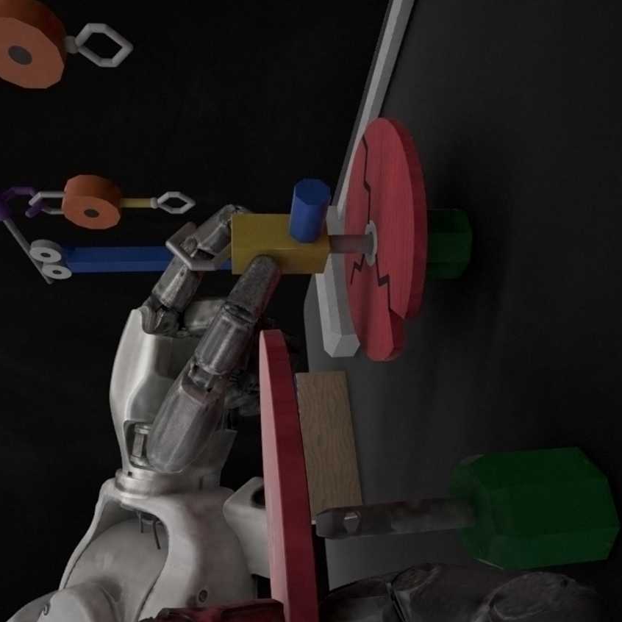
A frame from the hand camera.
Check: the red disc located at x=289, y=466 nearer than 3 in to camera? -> nope
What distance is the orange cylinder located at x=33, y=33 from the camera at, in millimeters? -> approximately 259 mm
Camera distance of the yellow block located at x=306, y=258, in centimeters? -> approximately 24.2 cm
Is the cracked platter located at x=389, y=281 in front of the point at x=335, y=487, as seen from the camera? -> yep
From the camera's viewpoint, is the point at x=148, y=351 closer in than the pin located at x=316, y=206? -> nope
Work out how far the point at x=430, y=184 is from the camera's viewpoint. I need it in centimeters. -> approximately 29.6 cm
